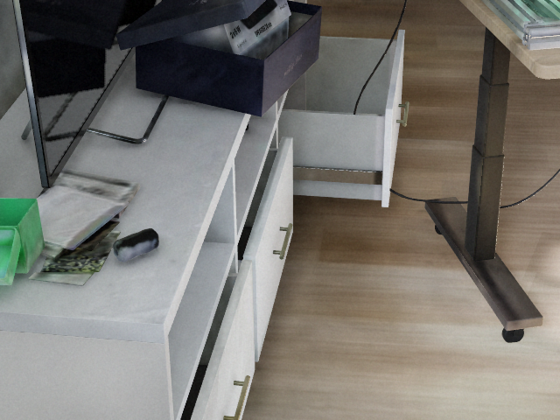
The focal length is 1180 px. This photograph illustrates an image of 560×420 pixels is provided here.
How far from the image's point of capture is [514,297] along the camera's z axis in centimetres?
260.0

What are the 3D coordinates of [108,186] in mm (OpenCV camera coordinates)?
(-285, -39, 1956)

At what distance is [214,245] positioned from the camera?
219.4 cm

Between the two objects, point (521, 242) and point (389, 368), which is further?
point (521, 242)

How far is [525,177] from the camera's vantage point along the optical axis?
3256 millimetres

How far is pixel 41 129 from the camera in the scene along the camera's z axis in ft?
6.034

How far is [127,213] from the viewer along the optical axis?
1.896m

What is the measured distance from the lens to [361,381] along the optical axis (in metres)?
2.486

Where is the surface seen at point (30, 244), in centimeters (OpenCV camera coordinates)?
(-36.9, 5.1, 173.3)

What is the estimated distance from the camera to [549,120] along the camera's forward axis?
140.31 inches

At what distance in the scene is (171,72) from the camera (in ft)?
7.336

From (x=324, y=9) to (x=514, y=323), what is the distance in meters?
2.152

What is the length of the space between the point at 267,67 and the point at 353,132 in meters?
0.678

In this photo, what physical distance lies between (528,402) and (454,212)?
2.127 feet

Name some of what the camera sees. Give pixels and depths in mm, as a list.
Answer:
- dark navy box (227,76): 2192 mm
- green container (7,231): 1693 mm
- flat rectangular package (87,209): 1880 mm

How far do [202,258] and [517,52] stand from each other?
70.1 centimetres

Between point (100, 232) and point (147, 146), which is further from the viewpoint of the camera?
point (147, 146)

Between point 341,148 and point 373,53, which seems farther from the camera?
point 373,53
